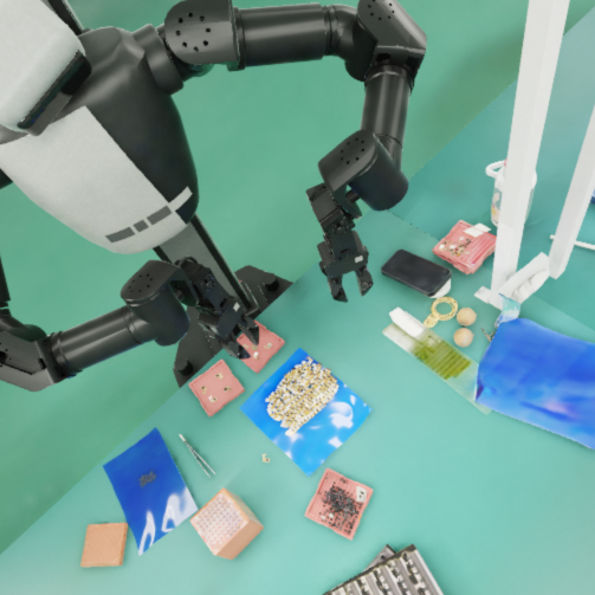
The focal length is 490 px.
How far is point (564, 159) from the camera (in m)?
1.184
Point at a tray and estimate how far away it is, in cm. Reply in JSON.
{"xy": [485, 243], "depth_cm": 110.0}
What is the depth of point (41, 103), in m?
0.648
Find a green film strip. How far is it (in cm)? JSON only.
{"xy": [434, 359], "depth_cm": 103.2}
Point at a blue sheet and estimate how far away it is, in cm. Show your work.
Position in the image: (154, 479)
Edge pixels: (120, 504), (180, 475)
Apparent size = √((180 - 120)² + (504 - 475)²) = 67 px
True size ≈ 14.7 cm
Distance = focal length × true size / apparent size = 490 × 14.7 / 67 = 107.5 cm
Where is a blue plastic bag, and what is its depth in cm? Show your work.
Position in the image: (566, 372)
Edge pixels: (549, 430), (578, 339)
Apparent size = √((578 - 549)² + (430 - 339)²) = 96 px
True size ≈ 19.0 cm
Distance = focal length × true size / apparent size = 490 × 19.0 / 96 = 97.0 cm
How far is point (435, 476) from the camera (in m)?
0.923
